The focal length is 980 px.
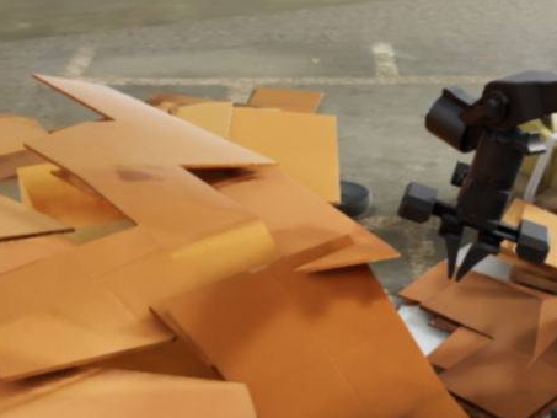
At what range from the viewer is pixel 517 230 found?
3.847 feet

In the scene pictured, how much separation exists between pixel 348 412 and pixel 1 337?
35.0 cm

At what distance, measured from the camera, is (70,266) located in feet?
3.266

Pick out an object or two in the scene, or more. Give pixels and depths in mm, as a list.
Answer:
- cardboard sheet (186, 225): 1058 mm

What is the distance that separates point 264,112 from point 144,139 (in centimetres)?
41.1

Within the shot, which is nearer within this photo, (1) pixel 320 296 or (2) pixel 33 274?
(2) pixel 33 274

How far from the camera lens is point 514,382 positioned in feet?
3.959

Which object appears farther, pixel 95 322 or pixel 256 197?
pixel 256 197

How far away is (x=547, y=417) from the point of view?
3.846 ft

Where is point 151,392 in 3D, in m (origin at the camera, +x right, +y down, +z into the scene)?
(-0.115, 0.167, 0.897)

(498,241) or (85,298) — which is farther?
(498,241)

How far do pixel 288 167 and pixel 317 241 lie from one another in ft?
1.125

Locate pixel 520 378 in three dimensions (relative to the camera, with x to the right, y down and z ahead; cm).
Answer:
(30.5, 21.3, 121.5)

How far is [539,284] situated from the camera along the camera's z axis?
4.681ft

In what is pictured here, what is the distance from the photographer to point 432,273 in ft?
4.820

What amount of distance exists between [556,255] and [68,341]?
78.3cm

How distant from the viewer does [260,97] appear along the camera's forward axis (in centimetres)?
228.6

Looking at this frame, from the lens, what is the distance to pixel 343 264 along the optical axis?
1.090m
